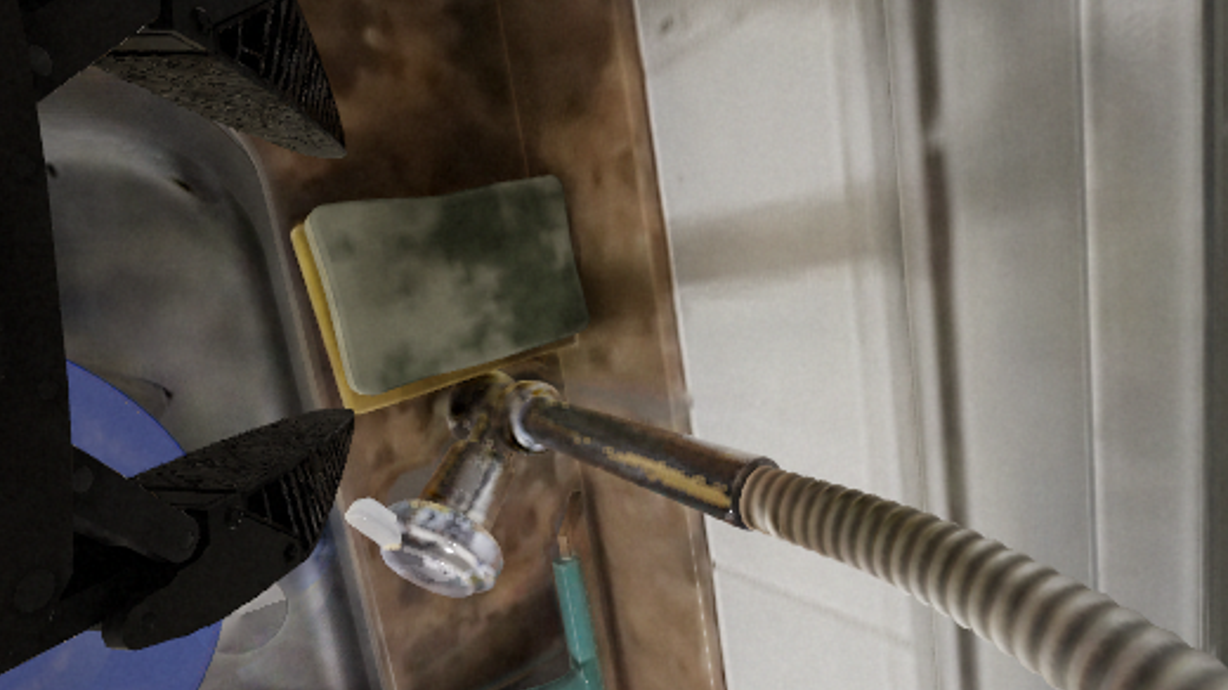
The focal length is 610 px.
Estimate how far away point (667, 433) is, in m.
0.176
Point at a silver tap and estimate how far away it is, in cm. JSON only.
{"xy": [485, 447], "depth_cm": 24.3}
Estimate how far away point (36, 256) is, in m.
0.065
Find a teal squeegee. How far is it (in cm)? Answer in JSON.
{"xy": [582, 608], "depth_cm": 29.6}
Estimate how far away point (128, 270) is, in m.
0.322
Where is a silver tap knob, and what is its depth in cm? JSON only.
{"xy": [438, 549], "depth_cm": 21.1}
